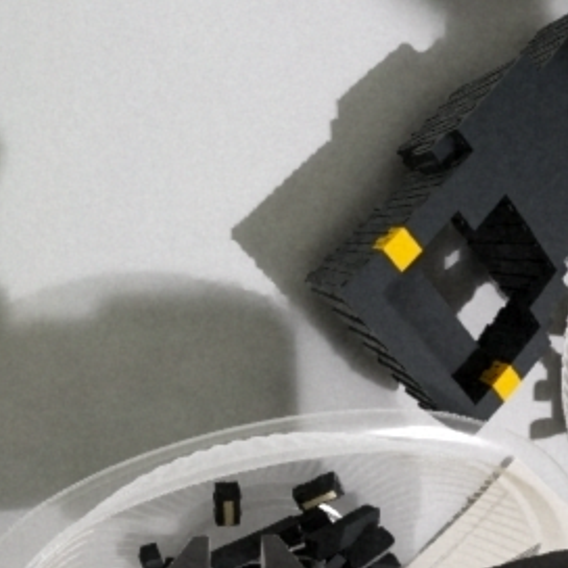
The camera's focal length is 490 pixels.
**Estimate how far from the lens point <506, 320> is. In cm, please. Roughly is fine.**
13 centimetres

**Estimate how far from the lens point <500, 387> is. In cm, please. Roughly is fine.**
12 centimetres

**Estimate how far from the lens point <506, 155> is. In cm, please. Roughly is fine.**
11 centimetres

